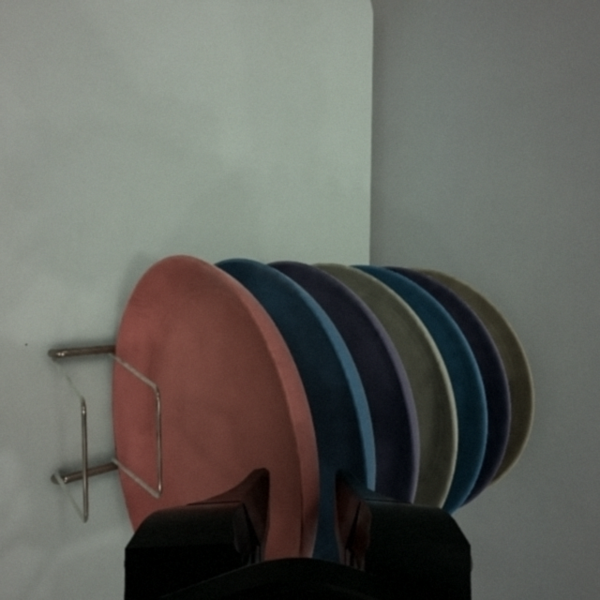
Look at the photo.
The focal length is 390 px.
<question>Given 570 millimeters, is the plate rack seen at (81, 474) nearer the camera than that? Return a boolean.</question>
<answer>true</answer>
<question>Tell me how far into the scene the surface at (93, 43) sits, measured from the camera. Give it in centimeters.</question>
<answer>Its depth is about 27.9 centimeters.</answer>
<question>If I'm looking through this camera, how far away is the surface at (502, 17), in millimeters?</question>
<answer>That's 384 millimeters.</answer>
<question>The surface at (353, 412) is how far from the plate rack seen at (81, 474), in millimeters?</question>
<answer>Just about 198 millimeters.</answer>
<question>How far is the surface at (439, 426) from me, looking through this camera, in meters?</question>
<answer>0.235 meters, roughly.</answer>
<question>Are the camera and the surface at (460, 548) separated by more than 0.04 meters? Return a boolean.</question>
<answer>true</answer>
